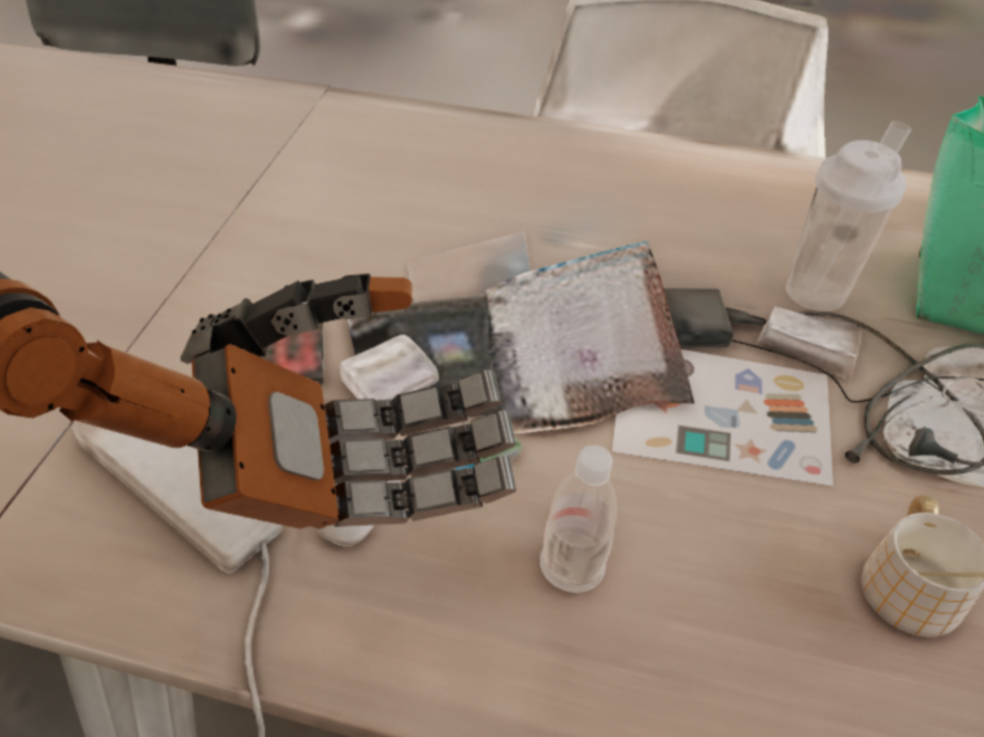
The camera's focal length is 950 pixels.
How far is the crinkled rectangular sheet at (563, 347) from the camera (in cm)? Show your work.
Actual span ~ 21.8 cm
Opposite edges: (490, 366), (672, 321)
Apparent span = sqrt((672 - 490)**2 + (366 - 321)**2) = 187 px
Distance from the camera = focal length * actual span / apparent span = 950 * 21.8 / 187 = 110.7 cm
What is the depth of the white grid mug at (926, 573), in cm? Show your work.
Actual span ~ 11.2 cm
Opposite edges: (889, 623), (964, 525)
Apparent span = sqrt((964 - 889)**2 + (623 - 525)**2) = 123 px
Distance from the camera = focal length * actual span / apparent span = 950 * 11.2 / 123 = 86.5 cm
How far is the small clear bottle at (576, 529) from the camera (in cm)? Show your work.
Actual span ~ 6.0 cm
Opposite edges: (546, 523), (612, 538)
Apparent span = sqrt((612 - 546)**2 + (538 - 523)**2) = 68 px
Distance from the camera = focal length * actual span / apparent span = 950 * 6.0 / 68 = 83.8 cm
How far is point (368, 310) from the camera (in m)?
0.71
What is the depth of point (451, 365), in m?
1.11
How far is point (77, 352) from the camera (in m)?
0.56
